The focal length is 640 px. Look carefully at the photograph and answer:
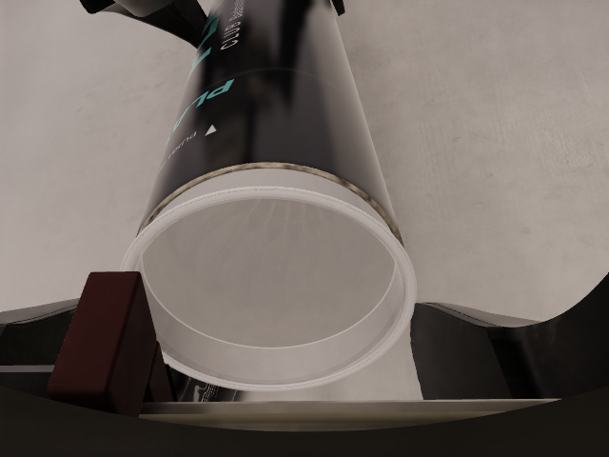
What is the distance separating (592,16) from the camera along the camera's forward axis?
419mm

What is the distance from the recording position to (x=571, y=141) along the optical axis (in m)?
0.379

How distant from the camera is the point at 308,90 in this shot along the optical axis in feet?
0.583

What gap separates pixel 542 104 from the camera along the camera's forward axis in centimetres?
39.9

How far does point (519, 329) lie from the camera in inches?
3.43

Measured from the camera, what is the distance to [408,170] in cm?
40.9

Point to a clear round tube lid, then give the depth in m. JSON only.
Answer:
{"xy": [337, 259], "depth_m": 0.157}

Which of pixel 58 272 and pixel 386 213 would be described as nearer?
pixel 386 213

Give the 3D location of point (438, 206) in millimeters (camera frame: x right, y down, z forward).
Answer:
(82, -14, 388)

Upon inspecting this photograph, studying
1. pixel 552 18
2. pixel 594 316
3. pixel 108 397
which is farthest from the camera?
pixel 552 18

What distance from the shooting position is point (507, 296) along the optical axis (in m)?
0.345

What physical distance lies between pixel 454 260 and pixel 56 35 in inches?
19.06

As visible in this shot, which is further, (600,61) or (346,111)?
(600,61)

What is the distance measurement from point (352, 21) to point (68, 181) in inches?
10.35

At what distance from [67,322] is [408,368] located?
10.29 inches

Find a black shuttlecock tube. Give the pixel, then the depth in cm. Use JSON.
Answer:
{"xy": [289, 82], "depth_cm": 17.9}

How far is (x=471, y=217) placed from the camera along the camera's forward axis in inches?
14.83

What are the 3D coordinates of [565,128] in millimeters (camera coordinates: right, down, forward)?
(158, -61, 385)

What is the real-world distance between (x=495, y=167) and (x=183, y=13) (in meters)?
0.203
